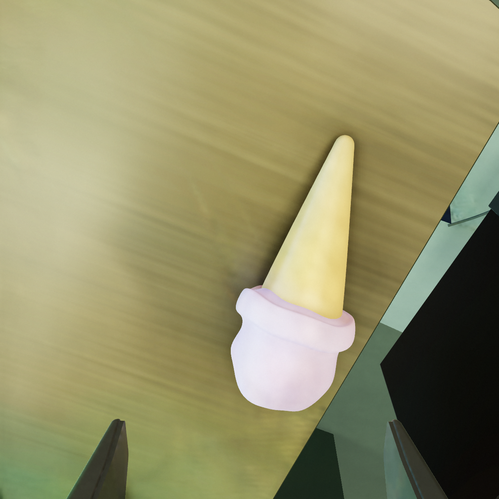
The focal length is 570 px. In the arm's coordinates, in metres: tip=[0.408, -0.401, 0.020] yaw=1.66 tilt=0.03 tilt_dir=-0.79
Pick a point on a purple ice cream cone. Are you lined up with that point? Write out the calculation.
Purple ice cream cone: pixel (291, 309)
Spot straight below the gripper: (257, 341)
Error right in the picture ≈ 0.011 m
Error up in the picture ≈ 0.012 m
Picture right, in the arm's axes = (cos(yaw), sin(yaw)) = (cos(1.66), sin(1.66)) = (-0.089, 0.996)
Picture up, in the arm's axes = (-sin(yaw), cos(yaw)) = (-0.996, -0.089)
Move = error right × picture right + error up × picture up = 0.011 × (-0.089, 0.996) + 0.012 × (-0.996, -0.089) = (-0.013, 0.010) m
New position = tip + move = (0.408, -0.401) + (-0.013, 0.010) = (0.395, -0.391) m
Distance to move = √((-0.013)² + 0.010²) = 0.016 m
Lined up (within 0.02 m)? 0.016 < 0.02, so yes
